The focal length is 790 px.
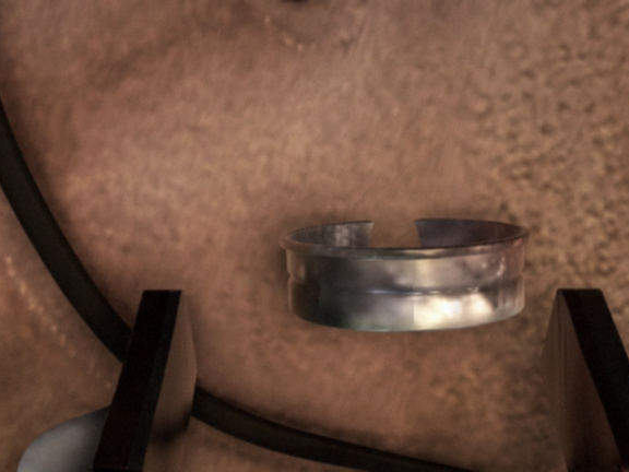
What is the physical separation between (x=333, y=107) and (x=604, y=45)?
0.187 ft

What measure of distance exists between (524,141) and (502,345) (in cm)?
4.3

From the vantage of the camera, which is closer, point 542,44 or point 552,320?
point 552,320

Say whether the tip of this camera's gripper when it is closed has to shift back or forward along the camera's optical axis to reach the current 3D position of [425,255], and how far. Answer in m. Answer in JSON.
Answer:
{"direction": "back", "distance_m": 0.026}

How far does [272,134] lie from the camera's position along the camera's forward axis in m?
0.163

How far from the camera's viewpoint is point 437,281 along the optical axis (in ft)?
0.401

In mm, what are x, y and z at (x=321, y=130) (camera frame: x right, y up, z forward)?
(1, 22, 163)

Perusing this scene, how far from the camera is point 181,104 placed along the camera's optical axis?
160 millimetres

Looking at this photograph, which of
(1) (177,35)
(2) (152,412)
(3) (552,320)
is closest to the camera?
(2) (152,412)

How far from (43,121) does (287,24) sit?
0.053 meters

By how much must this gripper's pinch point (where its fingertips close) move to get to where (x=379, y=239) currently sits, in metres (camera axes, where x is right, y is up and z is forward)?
(0.003, 0.011, 0.017)

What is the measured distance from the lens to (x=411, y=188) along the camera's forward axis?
0.534 feet

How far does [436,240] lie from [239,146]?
1.77 inches

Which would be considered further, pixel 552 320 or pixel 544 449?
pixel 544 449

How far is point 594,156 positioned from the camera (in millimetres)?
163

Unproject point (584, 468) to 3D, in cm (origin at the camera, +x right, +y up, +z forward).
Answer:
(4.2, -3.6, 12.2)

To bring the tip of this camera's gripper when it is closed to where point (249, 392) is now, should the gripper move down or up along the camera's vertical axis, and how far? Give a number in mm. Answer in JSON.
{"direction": "down", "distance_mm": 21}

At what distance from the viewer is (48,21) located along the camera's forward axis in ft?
0.520

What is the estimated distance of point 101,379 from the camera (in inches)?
6.65

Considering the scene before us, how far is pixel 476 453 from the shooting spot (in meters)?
0.167

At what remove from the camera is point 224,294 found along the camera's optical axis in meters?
0.165

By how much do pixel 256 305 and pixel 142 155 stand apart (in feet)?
0.126

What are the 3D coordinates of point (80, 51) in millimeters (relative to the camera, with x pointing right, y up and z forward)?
(-47, 37, 158)

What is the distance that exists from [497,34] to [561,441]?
0.266 ft

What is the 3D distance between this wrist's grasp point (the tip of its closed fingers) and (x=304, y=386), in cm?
3.0

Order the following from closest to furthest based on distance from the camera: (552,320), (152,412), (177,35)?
(152,412) → (552,320) → (177,35)
